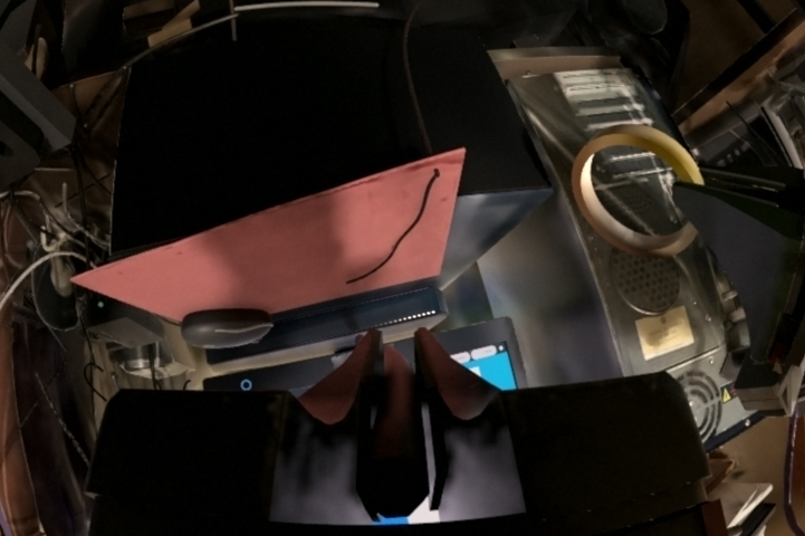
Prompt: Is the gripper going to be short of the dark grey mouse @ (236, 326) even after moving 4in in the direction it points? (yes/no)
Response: yes

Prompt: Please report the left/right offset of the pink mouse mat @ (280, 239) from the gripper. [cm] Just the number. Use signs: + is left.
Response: +7

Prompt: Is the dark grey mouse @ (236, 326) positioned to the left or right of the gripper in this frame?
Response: left

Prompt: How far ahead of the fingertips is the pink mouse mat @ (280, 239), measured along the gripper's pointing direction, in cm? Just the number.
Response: 10

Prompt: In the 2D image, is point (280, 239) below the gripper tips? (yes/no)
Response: no

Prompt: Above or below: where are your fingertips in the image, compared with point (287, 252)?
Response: below

